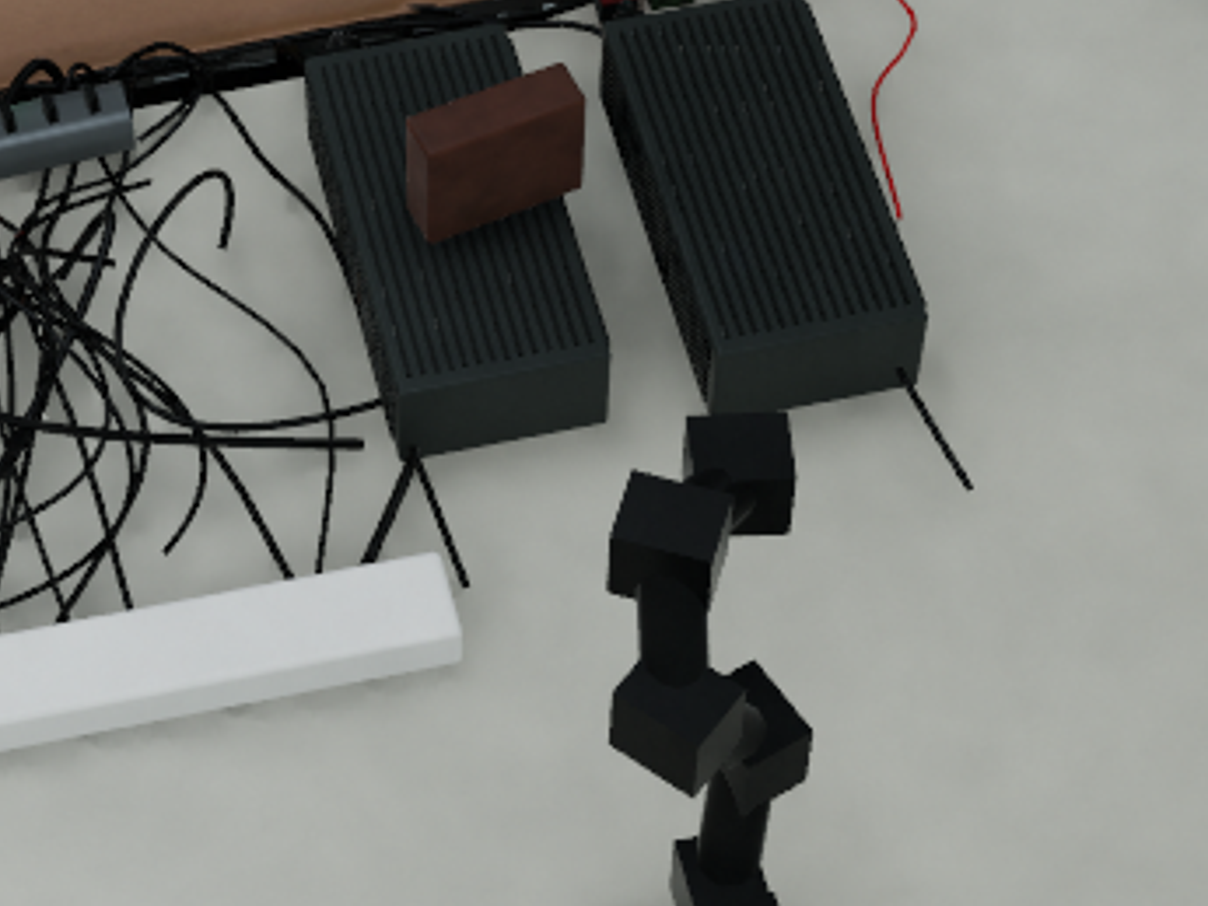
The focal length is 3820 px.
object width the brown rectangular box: 0.4ft
